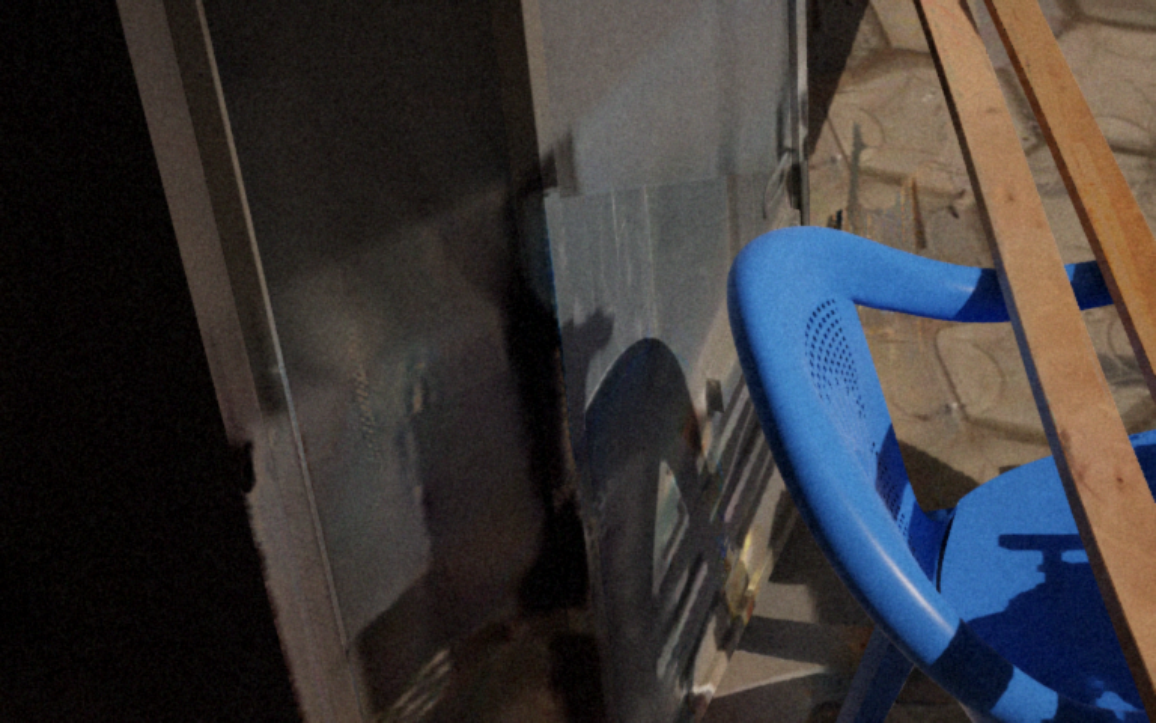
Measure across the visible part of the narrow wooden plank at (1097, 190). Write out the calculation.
True span ≈ 5.2 cm
Edges: (1071, 201), (1124, 179)
Apparent span = √((1124 − 1071)² + (201 − 179)²) = 57 px
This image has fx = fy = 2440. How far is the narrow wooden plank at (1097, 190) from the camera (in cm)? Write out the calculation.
Depth = focal length × true span ÷ apparent span = 2440 × 5.2 ÷ 57 = 222.6 cm
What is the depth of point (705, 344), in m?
2.305
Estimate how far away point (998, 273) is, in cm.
212.9
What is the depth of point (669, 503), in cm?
230.9
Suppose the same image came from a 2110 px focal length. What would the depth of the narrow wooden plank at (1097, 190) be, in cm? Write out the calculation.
Depth = focal length × true span ÷ apparent span = 2110 × 5.2 ÷ 57 = 192.5 cm
